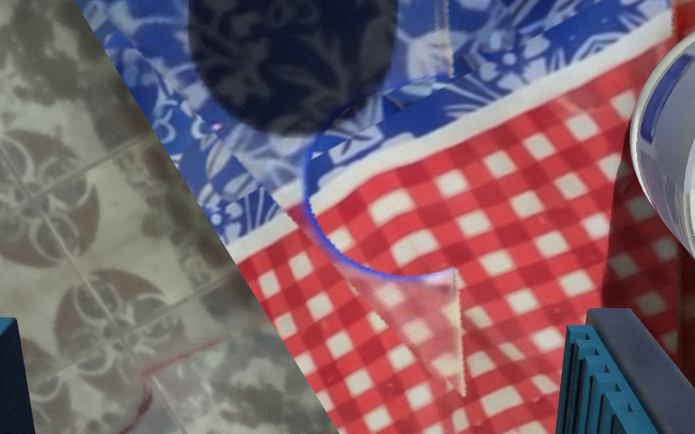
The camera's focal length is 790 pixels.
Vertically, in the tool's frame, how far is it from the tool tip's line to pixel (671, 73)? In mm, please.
Up 18 millimetres
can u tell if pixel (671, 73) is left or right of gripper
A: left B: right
B
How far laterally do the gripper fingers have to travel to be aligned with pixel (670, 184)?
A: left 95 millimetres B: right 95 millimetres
B
